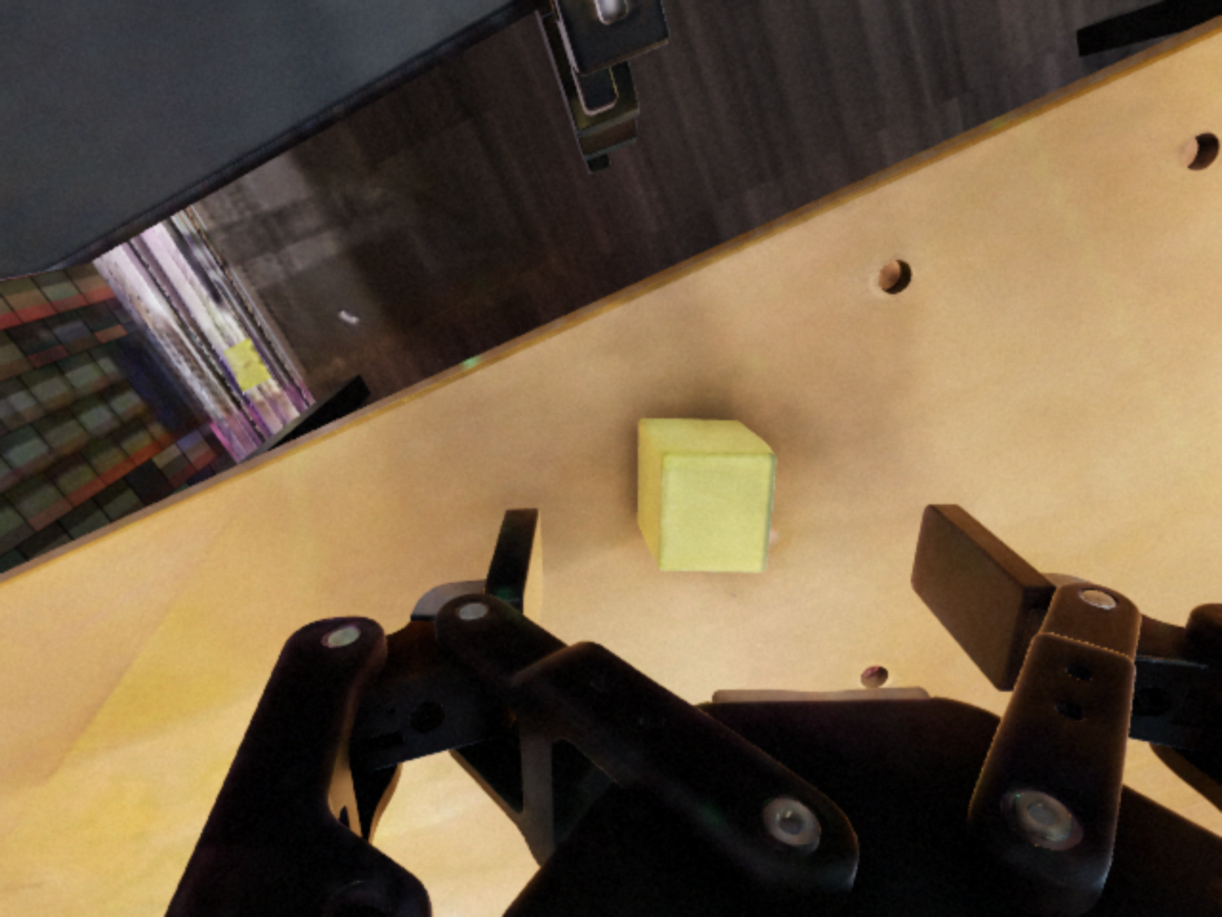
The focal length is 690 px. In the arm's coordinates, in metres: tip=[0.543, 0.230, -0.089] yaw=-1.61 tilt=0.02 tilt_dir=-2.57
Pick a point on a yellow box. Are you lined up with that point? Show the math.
Yellow box: at (713, 516)
Where the gripper would land: (712, 503)
Gap right in the image: about 0.000 m
Gap up in the image: about -0.004 m
Image right, in the arm's axes = (cos(yaw), sin(yaw)) = (cos(-1.61), sin(-1.61)) = (-0.039, -0.999)
Image up, in the arm's axes = (-sin(yaw), cos(yaw)) = (0.999, -0.039)
Move = gap right * image right + gap up * image up = 0.000 * (-0.039, -0.999) + (-0.004) * (0.999, -0.039) = (-0.004, 0.000) m
Goal = tip + move = (0.543, 0.230) + (-0.004, 0.000) = (0.539, 0.230) m
Length of the move = sqrt((-0.004)^2 + 0.000^2) = 0.004 m
Lined up (within 0.02 m)? 0.004 < 0.02, so yes
